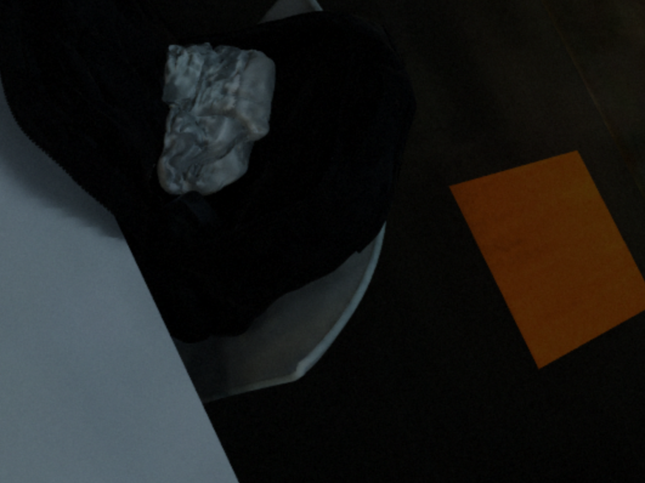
Depth estimate for the spot at (x=266, y=479), please.
A: 175.4 cm B: 95.5 cm C: 322.4 cm D: 51.9 cm
A
What's the camera depth reading for the spot at (x=227, y=401)?
A: 121.3 cm B: 257.1 cm C: 83.4 cm D: 176.6 cm
D
Estimate how far from the lens the spot at (x=245, y=272) is.
A: 132.7 cm B: 92.1 cm
B
Does the spot at (x=369, y=49) sit beyond the 160 cm mark from the camera?
A: Yes B: No
B
